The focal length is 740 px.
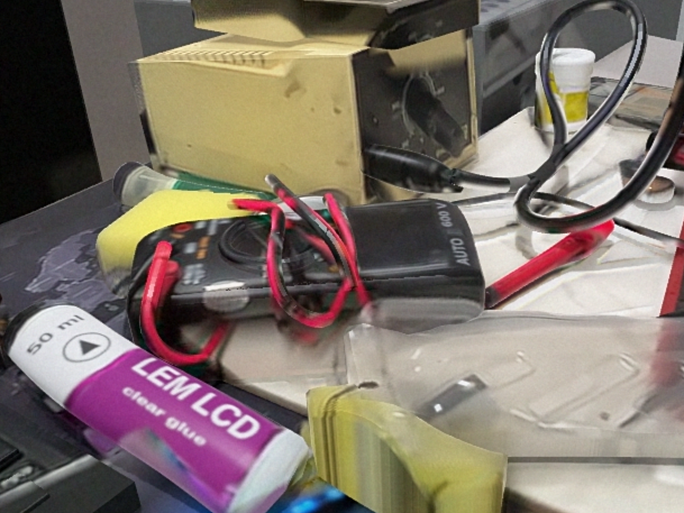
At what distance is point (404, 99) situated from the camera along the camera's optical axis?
0.36 metres

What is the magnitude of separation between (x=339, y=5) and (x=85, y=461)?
8.56 inches

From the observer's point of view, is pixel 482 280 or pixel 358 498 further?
pixel 482 280

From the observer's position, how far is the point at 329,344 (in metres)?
0.25

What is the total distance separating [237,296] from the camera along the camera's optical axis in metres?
0.24

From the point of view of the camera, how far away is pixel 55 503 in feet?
0.63

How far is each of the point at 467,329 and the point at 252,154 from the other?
16.3cm

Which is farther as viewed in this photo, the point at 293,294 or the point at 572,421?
the point at 293,294

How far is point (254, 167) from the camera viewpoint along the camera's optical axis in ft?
1.19

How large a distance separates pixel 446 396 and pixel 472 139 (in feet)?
0.77

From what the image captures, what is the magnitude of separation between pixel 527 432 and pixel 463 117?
0.23m

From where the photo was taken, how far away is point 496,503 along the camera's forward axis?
0.625 ft

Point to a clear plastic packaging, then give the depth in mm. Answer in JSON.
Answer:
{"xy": [568, 364], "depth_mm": 228}

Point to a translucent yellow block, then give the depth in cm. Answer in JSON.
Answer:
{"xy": [418, 460], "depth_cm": 18.3}

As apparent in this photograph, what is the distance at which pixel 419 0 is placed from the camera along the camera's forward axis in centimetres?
31.9

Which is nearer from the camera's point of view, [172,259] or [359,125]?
[172,259]

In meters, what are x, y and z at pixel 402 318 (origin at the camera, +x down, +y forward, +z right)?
(0.021, 0.246, 0.020)

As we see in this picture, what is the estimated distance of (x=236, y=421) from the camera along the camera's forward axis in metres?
0.21

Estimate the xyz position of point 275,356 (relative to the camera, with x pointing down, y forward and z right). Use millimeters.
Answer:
(34, 250, -23)

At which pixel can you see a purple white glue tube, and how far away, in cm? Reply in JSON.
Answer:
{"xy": [144, 406], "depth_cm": 21.0}
